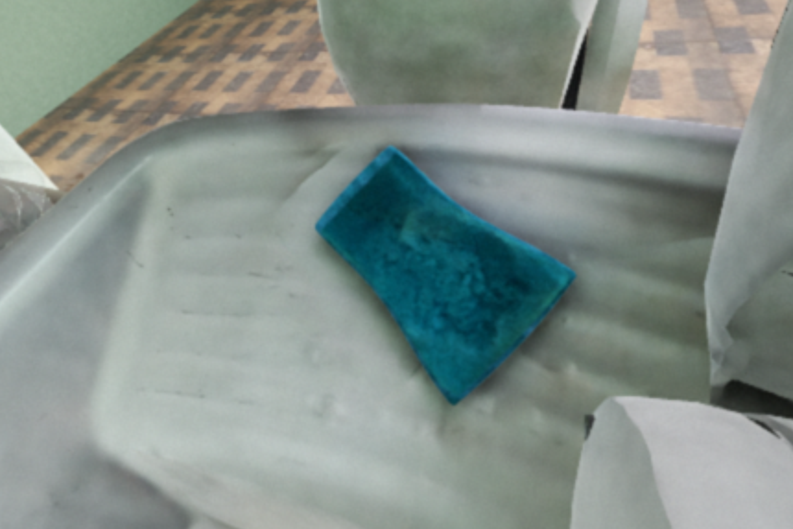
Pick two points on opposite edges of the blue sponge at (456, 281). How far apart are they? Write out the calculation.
True span ≈ 11.4 cm
Edges: (354, 179), (519, 344)
Apparent span = √((519 − 354)² + (344 − 179)²) = 233 px
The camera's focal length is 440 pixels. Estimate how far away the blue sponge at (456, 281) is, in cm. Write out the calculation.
Depth = focal length × true span ÷ apparent span = 440 × 11.4 ÷ 233 = 21.5 cm
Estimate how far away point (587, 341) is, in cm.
19.6
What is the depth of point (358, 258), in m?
0.228
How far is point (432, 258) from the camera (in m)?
0.213
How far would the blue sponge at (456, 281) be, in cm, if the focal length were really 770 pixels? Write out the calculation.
Depth = focal length × true span ÷ apparent span = 770 × 11.4 ÷ 233 = 37.7 cm
